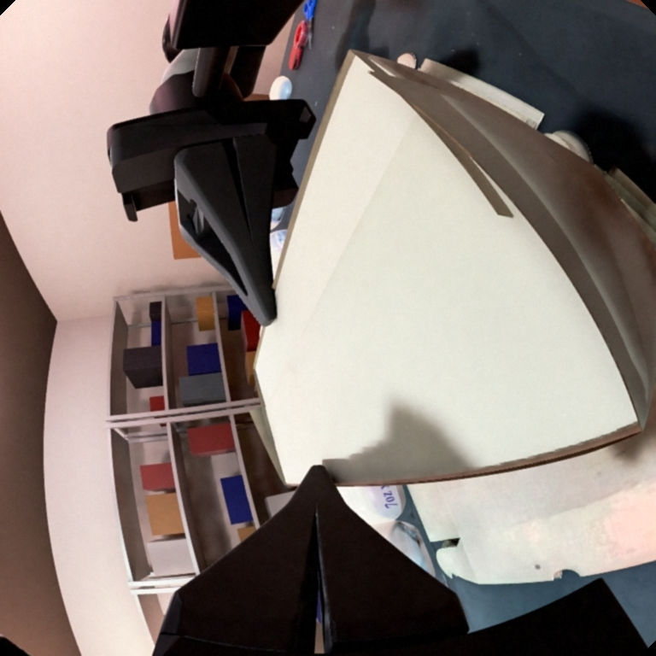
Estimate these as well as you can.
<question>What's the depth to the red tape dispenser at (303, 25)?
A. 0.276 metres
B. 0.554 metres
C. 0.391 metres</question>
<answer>C</answer>
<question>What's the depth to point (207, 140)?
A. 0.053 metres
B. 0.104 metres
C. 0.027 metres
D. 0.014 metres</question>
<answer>B</answer>
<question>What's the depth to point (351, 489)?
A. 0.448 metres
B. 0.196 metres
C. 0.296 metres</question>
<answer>C</answer>
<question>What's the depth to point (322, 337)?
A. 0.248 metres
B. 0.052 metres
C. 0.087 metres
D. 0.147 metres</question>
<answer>C</answer>
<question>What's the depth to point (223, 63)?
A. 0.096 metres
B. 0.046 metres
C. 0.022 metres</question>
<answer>A</answer>
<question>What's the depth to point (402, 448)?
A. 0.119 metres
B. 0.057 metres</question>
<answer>B</answer>
